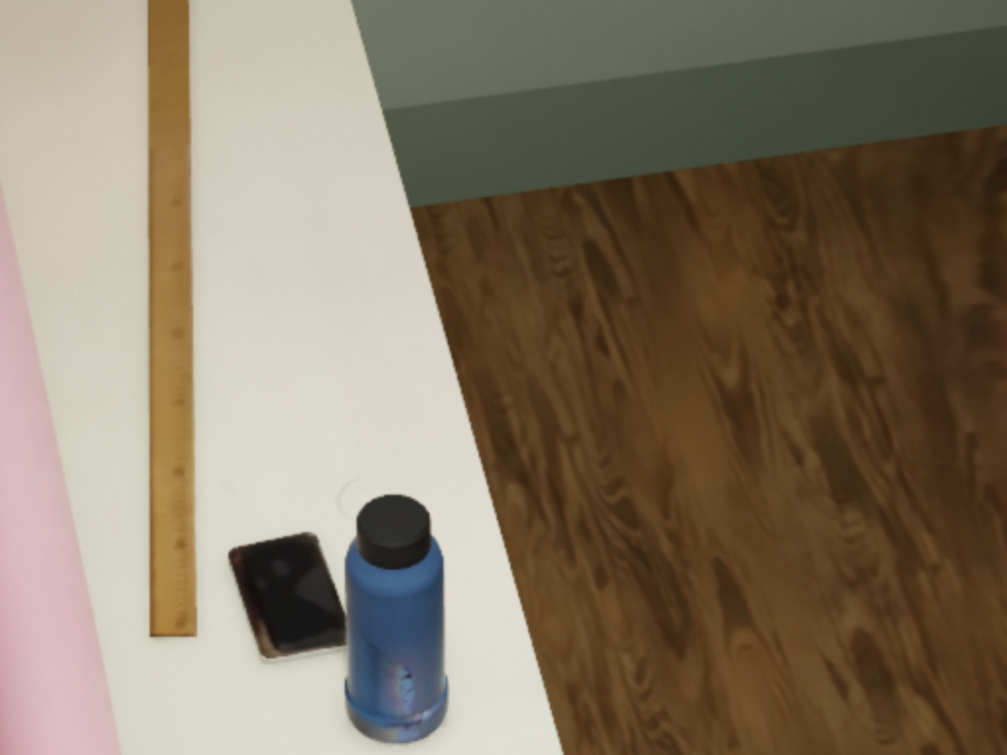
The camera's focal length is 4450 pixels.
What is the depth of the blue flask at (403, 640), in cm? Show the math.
Actual size ≈ 8.8 cm
Edge pixels: (347, 640), (445, 640)
Apparent size = 445 − 347 = 98 px
Distance = focal length × actual size / apparent size = 4450 × 8.8 / 98 = 399.6 cm
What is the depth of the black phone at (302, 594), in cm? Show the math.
Actual size ≈ 9.1 cm
Edge pixels: (244, 613), (334, 584)
Apparent size = √((334 − 244)² + (613 − 584)²) = 95 px
Distance = focal length × actual size / apparent size = 4450 × 9.1 / 95 = 426.3 cm
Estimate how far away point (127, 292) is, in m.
4.514
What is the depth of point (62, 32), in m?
4.813
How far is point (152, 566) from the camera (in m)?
4.230
